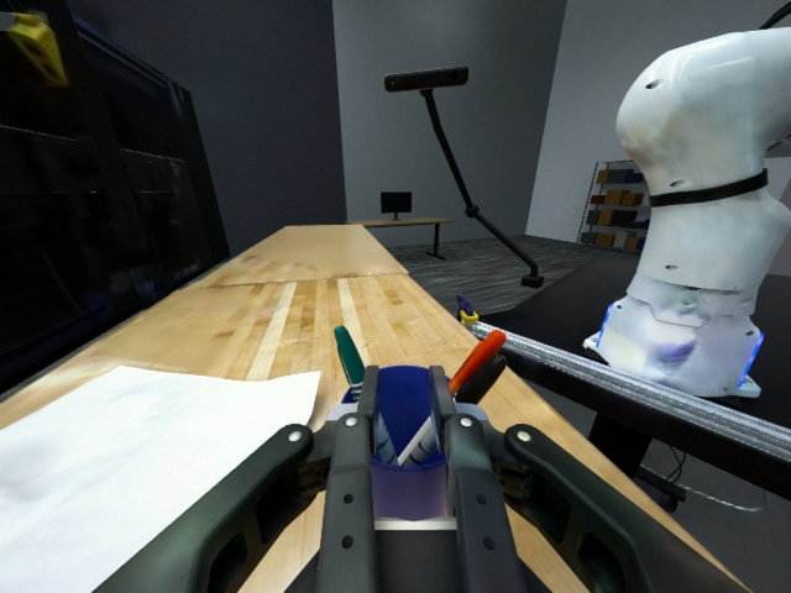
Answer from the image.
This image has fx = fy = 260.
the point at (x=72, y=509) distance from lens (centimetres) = 19
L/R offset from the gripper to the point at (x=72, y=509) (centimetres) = left: 24
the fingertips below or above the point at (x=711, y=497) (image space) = above
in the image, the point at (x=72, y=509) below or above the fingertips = below
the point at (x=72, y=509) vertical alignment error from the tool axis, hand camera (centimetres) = down: 12
